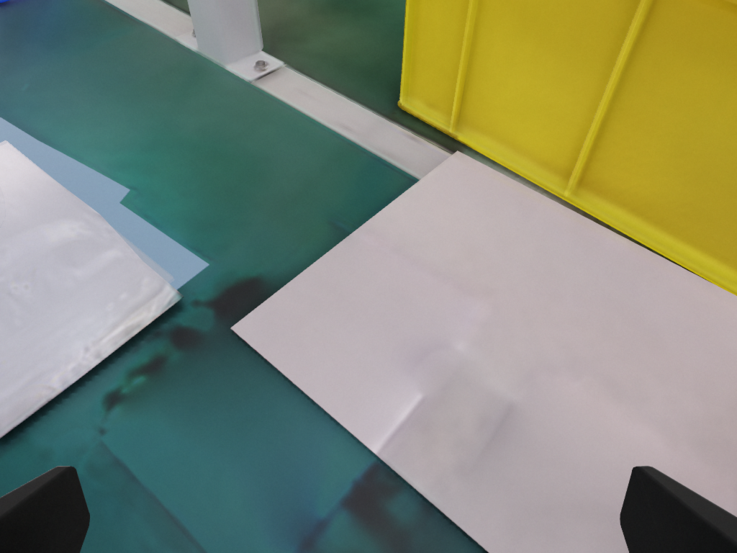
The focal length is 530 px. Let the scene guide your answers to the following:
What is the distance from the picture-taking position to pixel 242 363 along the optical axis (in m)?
0.261

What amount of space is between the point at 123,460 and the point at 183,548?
4.8cm

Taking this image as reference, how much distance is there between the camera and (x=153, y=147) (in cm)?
36.9

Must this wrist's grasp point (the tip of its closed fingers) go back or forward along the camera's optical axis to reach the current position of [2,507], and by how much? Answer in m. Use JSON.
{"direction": "back", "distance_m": 0.019}

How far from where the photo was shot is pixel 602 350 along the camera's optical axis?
266 mm

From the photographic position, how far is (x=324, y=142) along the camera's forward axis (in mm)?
377

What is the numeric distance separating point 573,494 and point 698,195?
0.577 feet

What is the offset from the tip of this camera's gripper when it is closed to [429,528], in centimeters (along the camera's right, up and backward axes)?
(2.7, -6.3, -11.7)

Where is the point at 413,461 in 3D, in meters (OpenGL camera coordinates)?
(0.019, -0.080, -0.228)

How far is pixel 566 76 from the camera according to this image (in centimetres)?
30.5

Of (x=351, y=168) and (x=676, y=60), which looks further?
(x=351, y=168)

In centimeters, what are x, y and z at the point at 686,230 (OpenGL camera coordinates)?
(18.1, 2.6, -30.1)

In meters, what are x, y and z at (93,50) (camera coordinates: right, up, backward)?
(-0.236, 0.194, -0.454)

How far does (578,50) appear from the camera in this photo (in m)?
0.292

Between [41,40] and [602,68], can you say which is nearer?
[602,68]

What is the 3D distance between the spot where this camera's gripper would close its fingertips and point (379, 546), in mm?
132

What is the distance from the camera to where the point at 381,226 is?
319mm

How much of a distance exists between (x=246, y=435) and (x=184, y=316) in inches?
3.03

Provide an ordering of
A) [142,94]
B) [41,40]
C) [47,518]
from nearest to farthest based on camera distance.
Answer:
1. [47,518]
2. [142,94]
3. [41,40]

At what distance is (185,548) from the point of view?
0.681 ft

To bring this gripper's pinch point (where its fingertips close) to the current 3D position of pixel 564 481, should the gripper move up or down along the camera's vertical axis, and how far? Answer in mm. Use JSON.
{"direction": "down", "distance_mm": 47}

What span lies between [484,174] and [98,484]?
10.94 inches

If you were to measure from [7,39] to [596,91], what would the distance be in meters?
0.483

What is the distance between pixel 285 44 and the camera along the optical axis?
18.68 inches

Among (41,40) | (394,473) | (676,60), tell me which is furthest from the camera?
(41,40)

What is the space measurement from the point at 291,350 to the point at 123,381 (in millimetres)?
81

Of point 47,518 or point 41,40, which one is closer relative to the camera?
point 47,518
